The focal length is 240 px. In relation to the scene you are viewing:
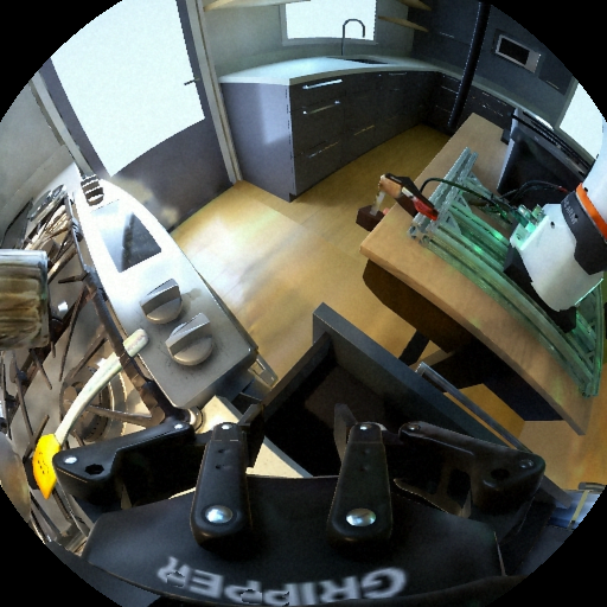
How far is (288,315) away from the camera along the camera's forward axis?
125.7cm

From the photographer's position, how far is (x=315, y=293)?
4.298ft

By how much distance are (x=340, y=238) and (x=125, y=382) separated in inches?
55.12

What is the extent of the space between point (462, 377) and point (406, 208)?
36.6cm

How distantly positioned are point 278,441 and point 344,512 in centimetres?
40.4

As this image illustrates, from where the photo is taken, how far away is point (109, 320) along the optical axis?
236 millimetres

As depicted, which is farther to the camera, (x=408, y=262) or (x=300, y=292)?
(x=300, y=292)

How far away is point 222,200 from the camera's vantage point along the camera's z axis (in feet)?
5.568

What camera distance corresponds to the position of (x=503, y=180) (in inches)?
13.32

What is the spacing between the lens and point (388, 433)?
87mm

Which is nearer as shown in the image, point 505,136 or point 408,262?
point 408,262

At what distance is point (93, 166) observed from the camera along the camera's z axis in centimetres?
82.9

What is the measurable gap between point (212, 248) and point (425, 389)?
149.4 centimetres

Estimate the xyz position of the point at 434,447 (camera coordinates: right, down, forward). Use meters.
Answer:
(0.044, 0.048, 0.063)

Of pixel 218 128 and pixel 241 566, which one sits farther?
pixel 218 128

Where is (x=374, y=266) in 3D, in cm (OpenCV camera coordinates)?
(12.9, -6.8, 43.0)

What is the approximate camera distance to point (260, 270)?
1.387 metres
